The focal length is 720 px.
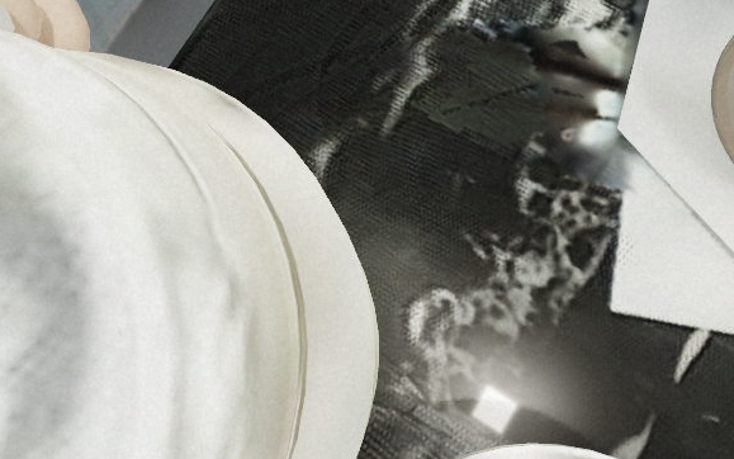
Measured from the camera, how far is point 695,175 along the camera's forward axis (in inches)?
8.44

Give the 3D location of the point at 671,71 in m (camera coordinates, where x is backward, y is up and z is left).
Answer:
(-0.219, 0.048, -0.091)

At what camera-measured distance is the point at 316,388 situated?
0.311 ft

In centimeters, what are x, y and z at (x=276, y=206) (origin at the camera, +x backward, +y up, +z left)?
(-9.8, 0.3, 1.2)

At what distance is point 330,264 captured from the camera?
0.332 feet

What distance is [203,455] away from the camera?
6.5 centimetres

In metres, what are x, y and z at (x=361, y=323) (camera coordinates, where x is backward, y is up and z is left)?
(-0.109, -0.014, 0.001)

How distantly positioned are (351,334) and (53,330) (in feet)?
0.18

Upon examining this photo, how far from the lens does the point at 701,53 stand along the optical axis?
0.22 m

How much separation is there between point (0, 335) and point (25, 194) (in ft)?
0.04

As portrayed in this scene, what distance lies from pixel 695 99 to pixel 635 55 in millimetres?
21

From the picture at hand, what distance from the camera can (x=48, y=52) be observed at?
0.07 m

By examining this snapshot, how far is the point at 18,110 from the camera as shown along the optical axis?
59mm

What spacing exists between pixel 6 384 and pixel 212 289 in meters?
0.02

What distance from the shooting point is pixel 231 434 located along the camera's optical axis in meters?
0.07

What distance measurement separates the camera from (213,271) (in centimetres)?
6.9

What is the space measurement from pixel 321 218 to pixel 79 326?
53mm
